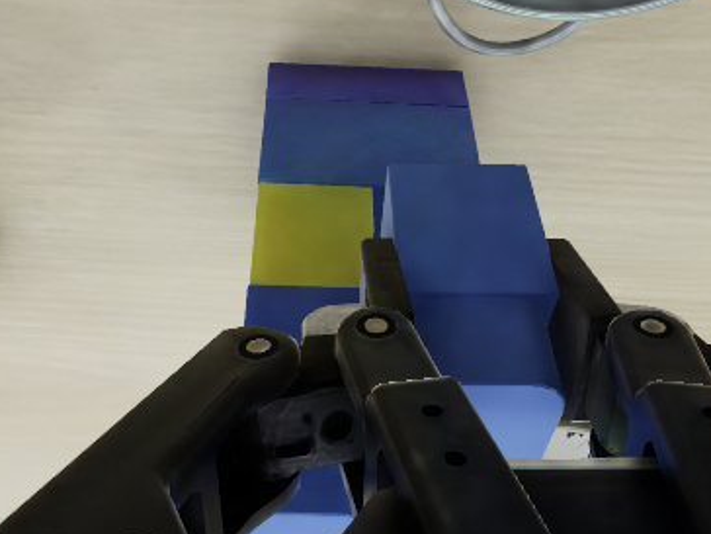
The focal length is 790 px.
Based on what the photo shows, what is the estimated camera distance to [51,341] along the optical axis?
1.161 ft

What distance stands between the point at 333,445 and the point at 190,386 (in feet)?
0.09

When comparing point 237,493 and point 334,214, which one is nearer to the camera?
point 237,493

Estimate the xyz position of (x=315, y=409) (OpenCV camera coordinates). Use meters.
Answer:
(-0.006, 0.022, 0.119)

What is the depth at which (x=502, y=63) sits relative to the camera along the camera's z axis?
25.7 cm

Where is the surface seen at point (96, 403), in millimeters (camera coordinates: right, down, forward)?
(-131, 69, 391)

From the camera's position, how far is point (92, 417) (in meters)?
0.40

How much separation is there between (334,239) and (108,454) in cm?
11.5

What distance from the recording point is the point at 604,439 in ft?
0.43

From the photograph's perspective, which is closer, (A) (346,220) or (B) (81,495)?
(B) (81,495)

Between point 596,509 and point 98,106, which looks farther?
point 98,106

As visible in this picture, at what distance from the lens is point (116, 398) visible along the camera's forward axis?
15.28 inches

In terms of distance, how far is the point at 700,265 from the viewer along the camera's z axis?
12.97 inches

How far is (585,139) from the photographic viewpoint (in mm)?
281

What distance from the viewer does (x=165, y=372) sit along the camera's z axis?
0.37 m

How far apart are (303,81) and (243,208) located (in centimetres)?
6.8

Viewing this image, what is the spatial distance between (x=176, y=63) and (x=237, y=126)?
30mm
